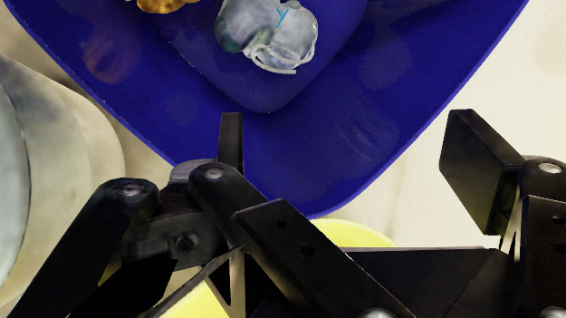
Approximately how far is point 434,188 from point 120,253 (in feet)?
0.814

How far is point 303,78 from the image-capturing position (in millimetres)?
295

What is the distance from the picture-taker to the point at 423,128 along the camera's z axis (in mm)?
222

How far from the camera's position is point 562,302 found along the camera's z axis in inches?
3.00

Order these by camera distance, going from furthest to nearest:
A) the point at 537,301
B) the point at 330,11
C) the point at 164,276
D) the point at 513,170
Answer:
the point at 330,11 → the point at 513,170 → the point at 537,301 → the point at 164,276

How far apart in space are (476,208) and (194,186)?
0.259 feet

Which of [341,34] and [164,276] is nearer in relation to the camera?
[164,276]

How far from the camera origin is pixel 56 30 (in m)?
0.218

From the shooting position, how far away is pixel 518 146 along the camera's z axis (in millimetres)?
319

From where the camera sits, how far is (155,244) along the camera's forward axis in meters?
0.113

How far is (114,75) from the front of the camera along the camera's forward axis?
0.762 ft

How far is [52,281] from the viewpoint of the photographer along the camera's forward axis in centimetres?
8.2

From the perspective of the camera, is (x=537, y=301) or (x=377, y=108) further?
(x=377, y=108)

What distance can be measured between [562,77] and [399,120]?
14.6 cm

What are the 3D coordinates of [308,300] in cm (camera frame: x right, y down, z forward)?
(0.4, 2.1, 7.5)

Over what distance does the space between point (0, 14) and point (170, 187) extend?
0.220 metres

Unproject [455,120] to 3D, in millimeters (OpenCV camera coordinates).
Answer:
(51, -11, 156)
